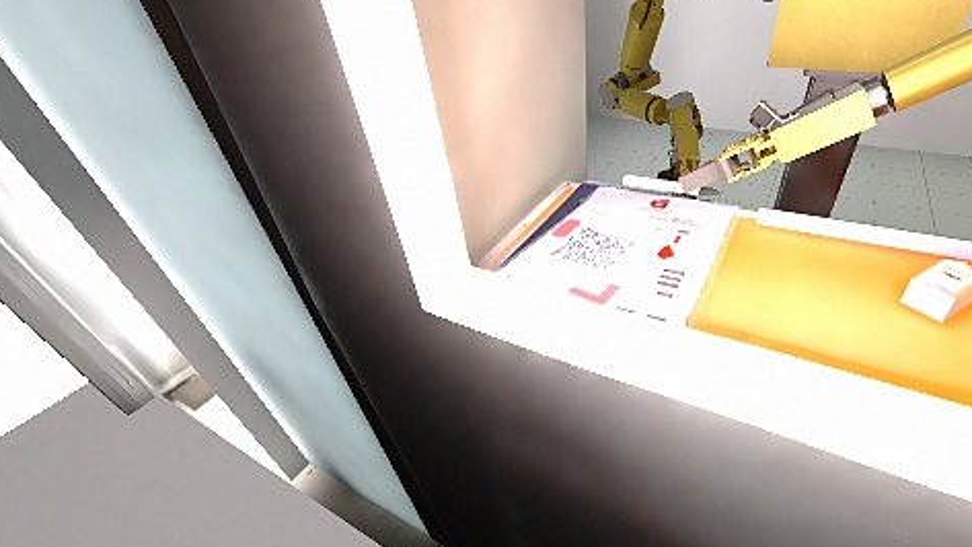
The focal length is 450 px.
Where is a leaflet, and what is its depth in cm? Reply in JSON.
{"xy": [685, 280], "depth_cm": 51.7}
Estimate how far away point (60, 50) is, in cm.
68.7
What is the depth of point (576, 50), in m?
0.715
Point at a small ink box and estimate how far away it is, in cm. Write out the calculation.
Location: (938, 293)
Endpoints: (933, 265), (961, 308)
Size in the image = √((961 − 933)² + (308 − 265)²) = 51 px
True size ≈ 5.0 cm
Distance from the camera = focal length × true size / size in the image = 450 × 5.0 / 51 = 44.1 cm
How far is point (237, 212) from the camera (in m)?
0.725
